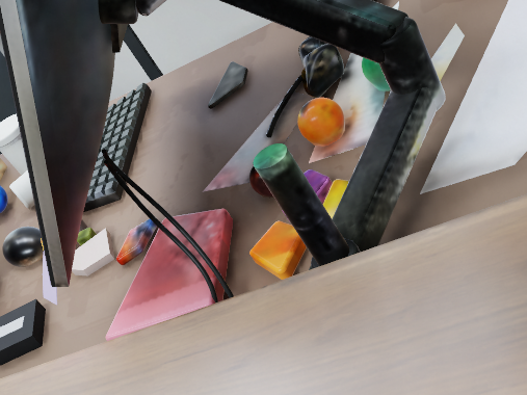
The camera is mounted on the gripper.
width of the orange ball seen at (x=322, y=119): 0.058 m
range to the orange ball seen at (x=322, y=119): 1.125 m
